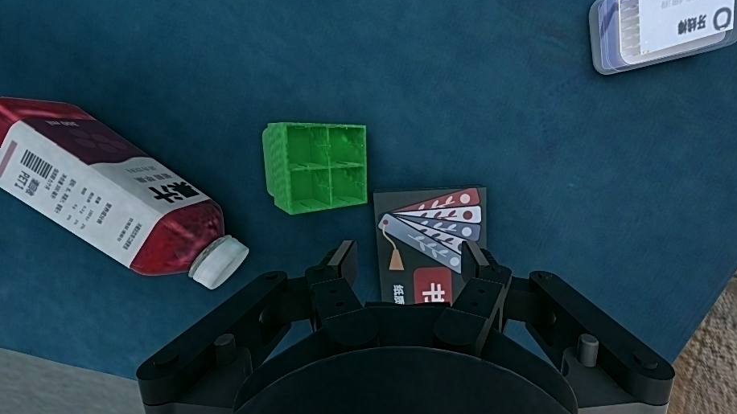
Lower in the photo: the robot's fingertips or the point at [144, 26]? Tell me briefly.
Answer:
In the photo, the robot's fingertips appear lower than the point at [144, 26].
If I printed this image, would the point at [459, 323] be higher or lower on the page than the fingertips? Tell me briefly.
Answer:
The point at [459, 323] is lower in the image.
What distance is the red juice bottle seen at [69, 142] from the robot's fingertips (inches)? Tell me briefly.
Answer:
Close to 9.7 in.
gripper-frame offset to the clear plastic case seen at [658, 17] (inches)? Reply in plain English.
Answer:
6.7 in right, 5.9 in up and 2.3 in forward, relative to the hand.
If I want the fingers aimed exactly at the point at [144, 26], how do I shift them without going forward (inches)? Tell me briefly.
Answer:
The move is 8.3 in left and 6.1 in up.
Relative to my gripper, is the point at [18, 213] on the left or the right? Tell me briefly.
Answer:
From what I can see, left.
